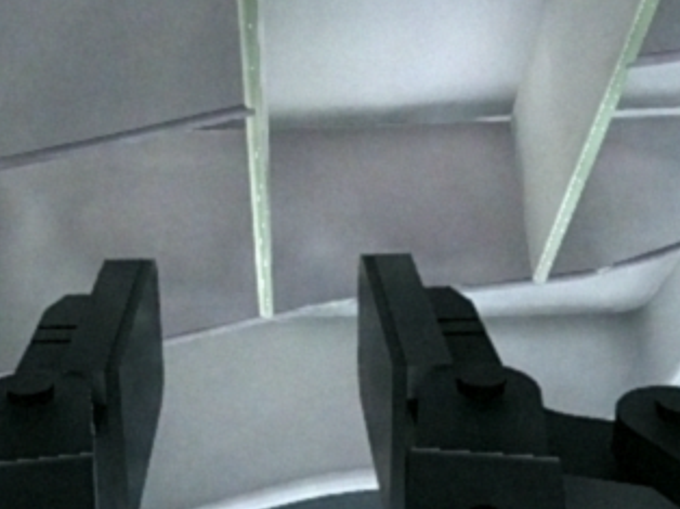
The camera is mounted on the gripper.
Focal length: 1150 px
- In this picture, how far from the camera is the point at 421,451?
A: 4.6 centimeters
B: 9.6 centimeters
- B
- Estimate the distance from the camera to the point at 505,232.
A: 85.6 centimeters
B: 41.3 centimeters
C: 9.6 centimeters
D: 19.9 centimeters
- D
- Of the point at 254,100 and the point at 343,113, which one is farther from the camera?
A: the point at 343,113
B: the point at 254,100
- A
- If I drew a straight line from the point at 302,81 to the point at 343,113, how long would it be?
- 1.3 centimeters
